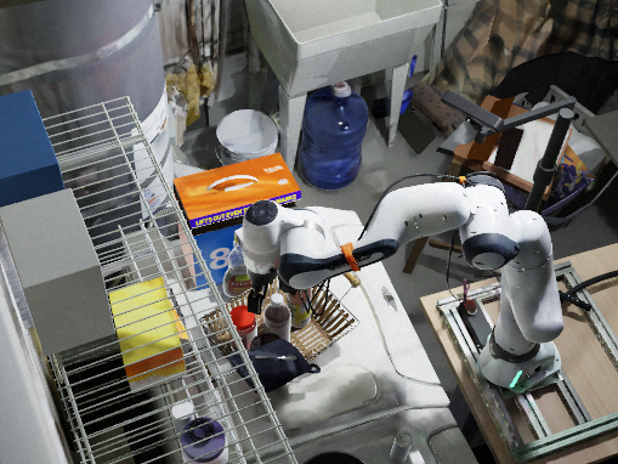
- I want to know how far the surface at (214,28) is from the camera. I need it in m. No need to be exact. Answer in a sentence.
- It's about 3.7 metres away.
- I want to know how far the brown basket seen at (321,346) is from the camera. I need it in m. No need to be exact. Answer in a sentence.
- It's about 2.4 metres away.
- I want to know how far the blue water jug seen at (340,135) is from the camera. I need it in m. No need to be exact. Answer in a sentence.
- It's about 3.7 metres away.
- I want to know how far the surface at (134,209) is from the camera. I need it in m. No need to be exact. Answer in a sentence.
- It's about 2.6 metres away.
